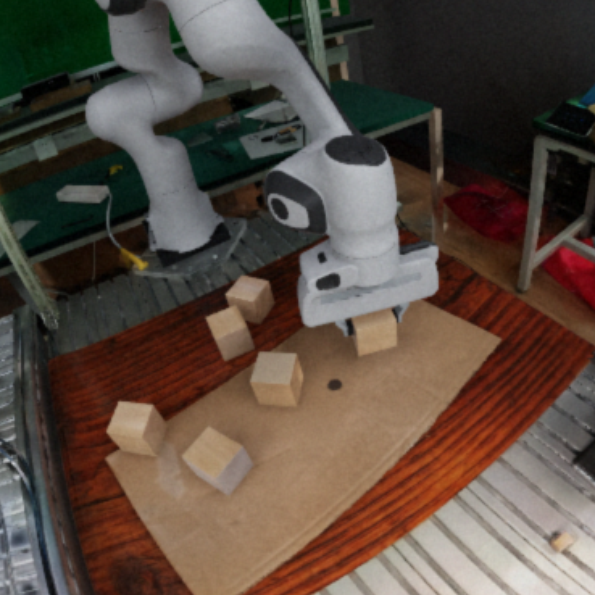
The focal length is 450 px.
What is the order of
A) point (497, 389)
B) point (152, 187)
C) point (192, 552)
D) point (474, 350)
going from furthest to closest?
1. point (152, 187)
2. point (474, 350)
3. point (497, 389)
4. point (192, 552)

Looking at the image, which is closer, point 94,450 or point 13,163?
point 94,450

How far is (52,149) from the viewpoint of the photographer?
1504 millimetres

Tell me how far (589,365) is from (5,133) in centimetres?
170.3

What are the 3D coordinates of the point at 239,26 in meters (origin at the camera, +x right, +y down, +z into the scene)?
(-0.070, -0.308, 0.441)

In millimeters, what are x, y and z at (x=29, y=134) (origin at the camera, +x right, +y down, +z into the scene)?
(-1096, -589, 1490)

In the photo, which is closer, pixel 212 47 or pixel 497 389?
pixel 212 47

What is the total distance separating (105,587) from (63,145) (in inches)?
62.08

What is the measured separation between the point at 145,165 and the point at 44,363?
0.47 metres

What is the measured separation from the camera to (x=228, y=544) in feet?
1.71

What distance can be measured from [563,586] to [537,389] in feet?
0.99

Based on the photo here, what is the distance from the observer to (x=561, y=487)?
486 millimetres

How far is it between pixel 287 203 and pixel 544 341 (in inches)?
18.82

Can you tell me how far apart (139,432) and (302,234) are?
23.59 inches

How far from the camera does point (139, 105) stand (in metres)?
0.74

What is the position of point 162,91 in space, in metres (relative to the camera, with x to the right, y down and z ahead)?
(-0.262, -0.378, 0.748)

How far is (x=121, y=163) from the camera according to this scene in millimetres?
1582

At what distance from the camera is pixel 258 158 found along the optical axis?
1.40 m

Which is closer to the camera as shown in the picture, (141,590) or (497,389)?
(141,590)

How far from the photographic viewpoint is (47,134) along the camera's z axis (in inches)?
60.03

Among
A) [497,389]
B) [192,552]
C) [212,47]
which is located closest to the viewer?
[212,47]

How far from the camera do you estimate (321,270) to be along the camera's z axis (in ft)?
1.83

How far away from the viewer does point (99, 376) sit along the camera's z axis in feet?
2.54
